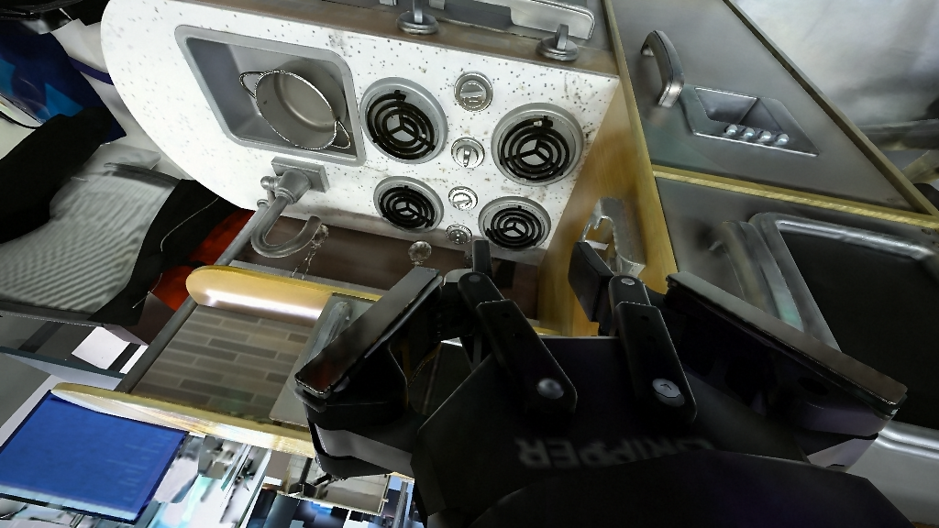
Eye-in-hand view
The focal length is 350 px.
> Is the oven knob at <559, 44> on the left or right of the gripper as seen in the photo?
right
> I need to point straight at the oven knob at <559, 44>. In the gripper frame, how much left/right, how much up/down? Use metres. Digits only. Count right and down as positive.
(0.085, -0.124)
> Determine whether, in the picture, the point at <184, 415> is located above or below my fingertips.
below
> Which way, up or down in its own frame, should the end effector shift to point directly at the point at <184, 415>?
down
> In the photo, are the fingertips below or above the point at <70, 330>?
above
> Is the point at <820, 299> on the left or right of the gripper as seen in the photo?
right
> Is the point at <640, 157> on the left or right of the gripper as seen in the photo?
right
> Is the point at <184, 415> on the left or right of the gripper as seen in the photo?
left
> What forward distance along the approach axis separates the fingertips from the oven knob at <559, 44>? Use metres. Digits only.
0.359
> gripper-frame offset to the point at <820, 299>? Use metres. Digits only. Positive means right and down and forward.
(0.216, 0.057, 0.049)
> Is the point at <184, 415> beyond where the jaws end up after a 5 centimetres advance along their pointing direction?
yes
